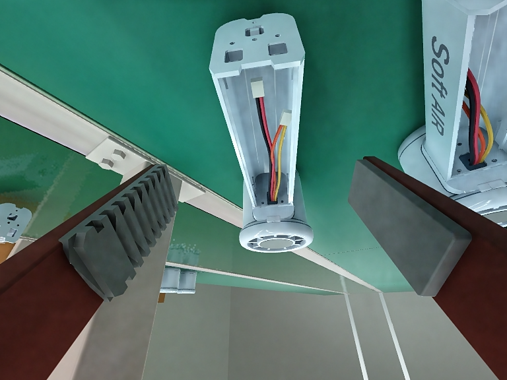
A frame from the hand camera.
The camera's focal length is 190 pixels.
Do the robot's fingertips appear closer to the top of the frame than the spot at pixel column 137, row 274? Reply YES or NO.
YES

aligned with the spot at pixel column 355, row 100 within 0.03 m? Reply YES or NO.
NO

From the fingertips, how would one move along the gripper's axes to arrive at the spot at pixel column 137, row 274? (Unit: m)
0.076 left / 0.071 down / 0.012 forward

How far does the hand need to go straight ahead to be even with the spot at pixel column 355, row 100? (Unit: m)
0.061

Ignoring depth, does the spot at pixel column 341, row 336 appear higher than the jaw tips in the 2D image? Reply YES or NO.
NO

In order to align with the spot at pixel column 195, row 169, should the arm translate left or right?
left

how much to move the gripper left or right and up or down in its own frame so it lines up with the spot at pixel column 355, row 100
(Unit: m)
0.057 right / 0.026 up

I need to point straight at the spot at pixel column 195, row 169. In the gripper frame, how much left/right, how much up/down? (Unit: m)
0.056 left / 0.032 down

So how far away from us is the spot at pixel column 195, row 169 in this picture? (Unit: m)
0.171

